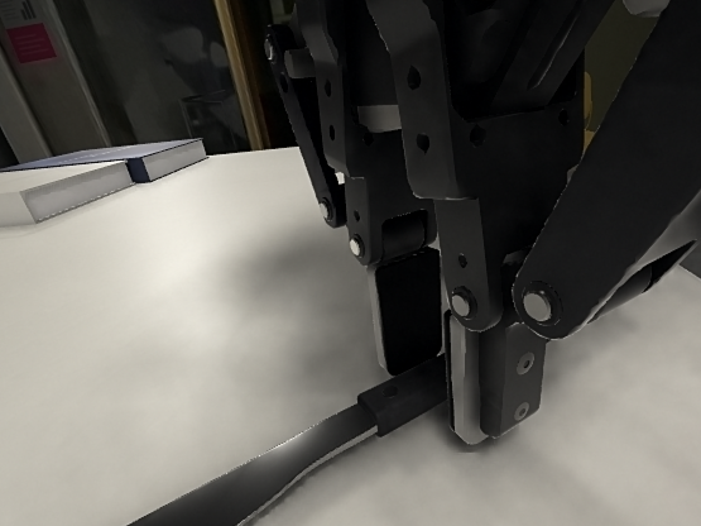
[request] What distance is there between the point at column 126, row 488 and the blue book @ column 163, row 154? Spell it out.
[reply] six hundred twenty-eight millimetres
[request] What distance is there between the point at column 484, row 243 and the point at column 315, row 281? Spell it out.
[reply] one hundred fifty-eight millimetres
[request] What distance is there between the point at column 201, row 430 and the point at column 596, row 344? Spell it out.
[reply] one hundred thirty-eight millimetres
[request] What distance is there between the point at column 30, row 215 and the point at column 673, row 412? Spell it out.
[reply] five hundred thirty-six millimetres
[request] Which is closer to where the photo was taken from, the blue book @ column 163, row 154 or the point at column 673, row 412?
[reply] the point at column 673, row 412
